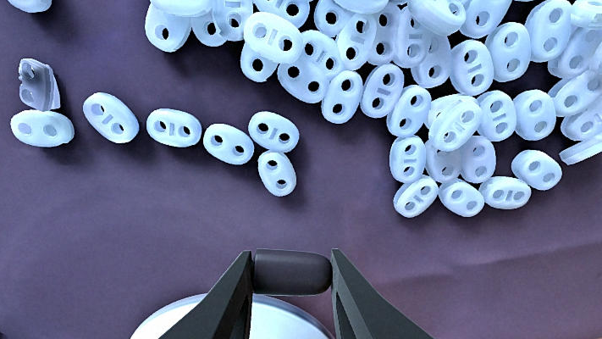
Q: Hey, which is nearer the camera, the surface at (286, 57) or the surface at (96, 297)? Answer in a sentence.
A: Of the surface at (286, 57) and the surface at (96, 297), the shallower in depth is the surface at (286, 57).
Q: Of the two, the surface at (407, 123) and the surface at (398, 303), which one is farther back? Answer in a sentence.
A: In terms of distance to the camera, between the surface at (407, 123) and the surface at (398, 303) the larger belongs to the surface at (398, 303).
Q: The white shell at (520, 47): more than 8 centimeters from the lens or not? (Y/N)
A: Y
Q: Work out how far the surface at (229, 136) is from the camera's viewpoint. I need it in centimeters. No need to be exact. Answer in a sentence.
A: The depth of the surface at (229, 136) is 13 centimeters.
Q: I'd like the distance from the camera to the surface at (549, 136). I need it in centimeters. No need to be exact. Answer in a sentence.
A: The z-distance from the camera to the surface at (549, 136) is 14 centimeters.
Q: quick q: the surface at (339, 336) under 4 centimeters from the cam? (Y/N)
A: N
